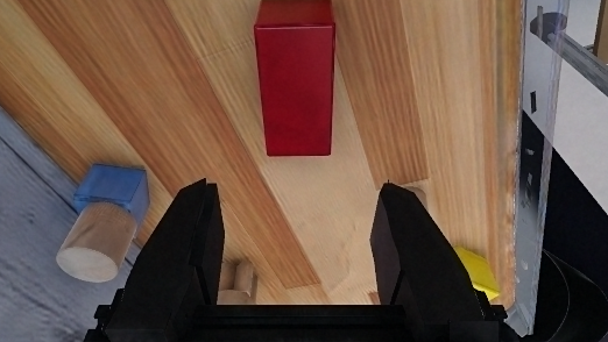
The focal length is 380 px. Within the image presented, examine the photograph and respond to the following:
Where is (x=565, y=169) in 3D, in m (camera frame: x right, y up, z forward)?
(0.372, 0.002, 0.561)

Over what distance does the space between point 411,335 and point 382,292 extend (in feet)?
0.078

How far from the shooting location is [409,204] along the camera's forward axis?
0.370 feet

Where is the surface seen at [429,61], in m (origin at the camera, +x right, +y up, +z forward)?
(0.057, 0.050, 0.178)

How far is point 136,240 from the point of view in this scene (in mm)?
263

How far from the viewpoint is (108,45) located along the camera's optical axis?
0.172 m

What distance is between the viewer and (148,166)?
8.63 inches

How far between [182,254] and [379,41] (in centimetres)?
12.7

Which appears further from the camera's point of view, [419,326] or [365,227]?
[365,227]

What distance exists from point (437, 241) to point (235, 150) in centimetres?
13.5

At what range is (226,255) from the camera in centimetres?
27.4

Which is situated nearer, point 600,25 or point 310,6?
point 310,6

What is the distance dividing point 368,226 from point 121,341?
0.191 meters

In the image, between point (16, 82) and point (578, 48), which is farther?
point (578, 48)

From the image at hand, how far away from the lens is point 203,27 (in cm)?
16.7

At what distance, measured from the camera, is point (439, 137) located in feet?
0.677

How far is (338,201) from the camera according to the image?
238 mm
